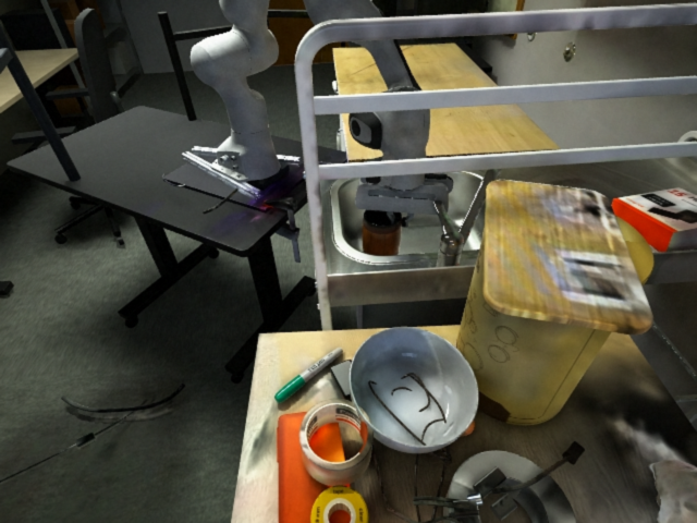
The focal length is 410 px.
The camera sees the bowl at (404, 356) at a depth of 649 mm.
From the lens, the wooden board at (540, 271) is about 416 mm away.
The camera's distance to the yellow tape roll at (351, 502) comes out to 474 mm.
